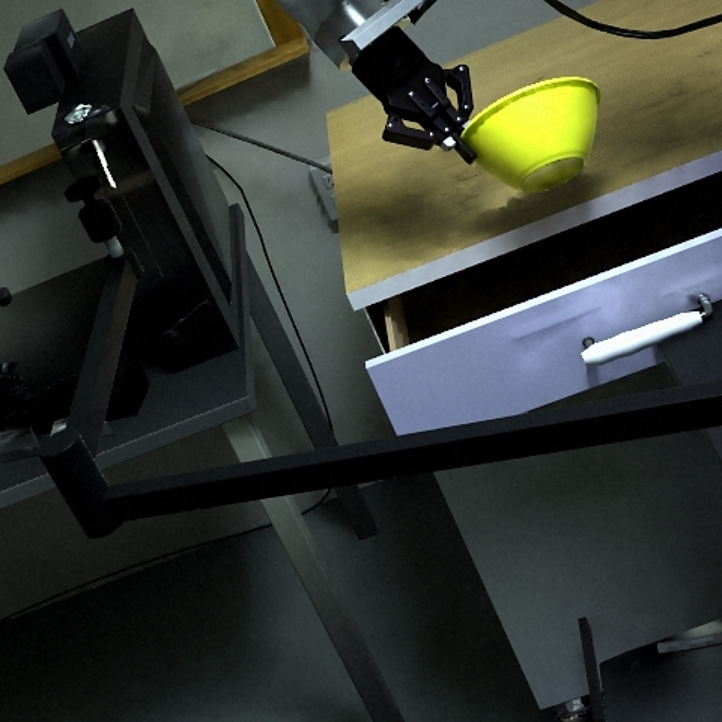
To fit around the yellow bowl, the fingers should spread 0.14 meters.
The yellow bowl lies at roughly 1.69 meters from the camera.
